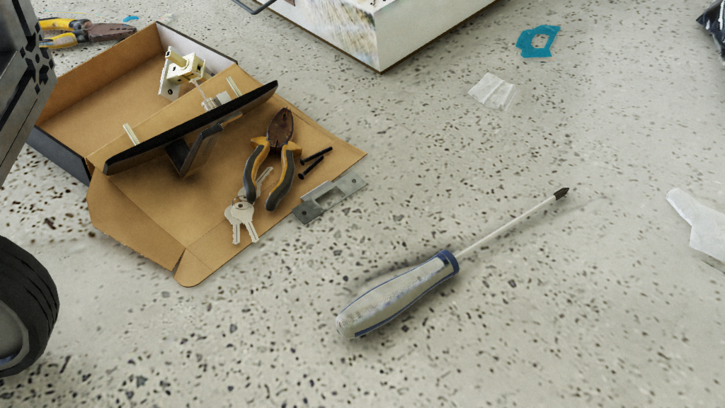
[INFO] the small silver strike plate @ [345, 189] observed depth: 88.2 cm
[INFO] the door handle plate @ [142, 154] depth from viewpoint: 86.7 cm
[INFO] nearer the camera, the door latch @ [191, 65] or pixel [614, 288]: Pixel [614, 288]
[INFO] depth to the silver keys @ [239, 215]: 86.1 cm
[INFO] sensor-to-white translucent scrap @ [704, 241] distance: 78.1 cm
